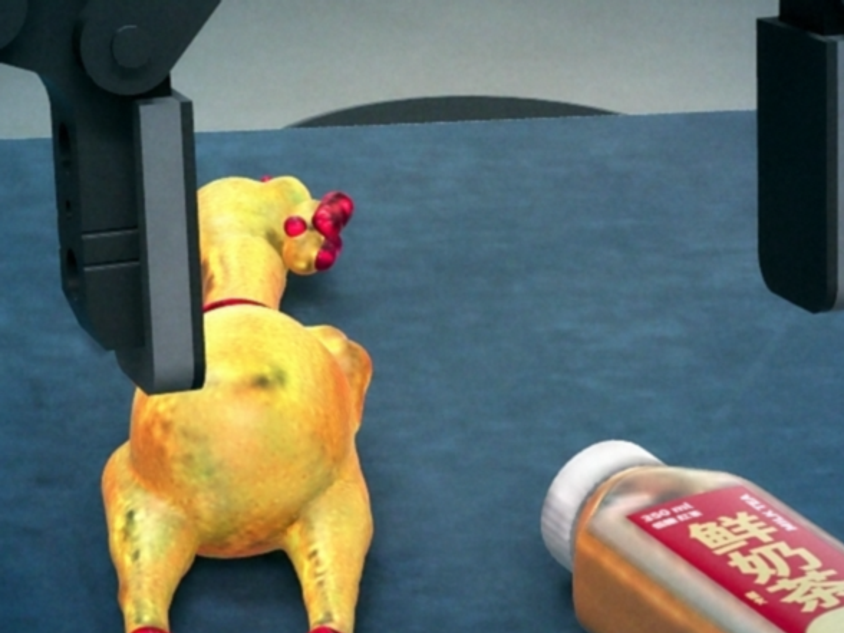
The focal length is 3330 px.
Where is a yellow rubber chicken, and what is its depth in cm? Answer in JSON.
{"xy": [246, 461], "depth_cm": 94.6}
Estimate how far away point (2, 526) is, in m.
0.990
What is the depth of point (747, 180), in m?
1.269
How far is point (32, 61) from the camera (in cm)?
40.0
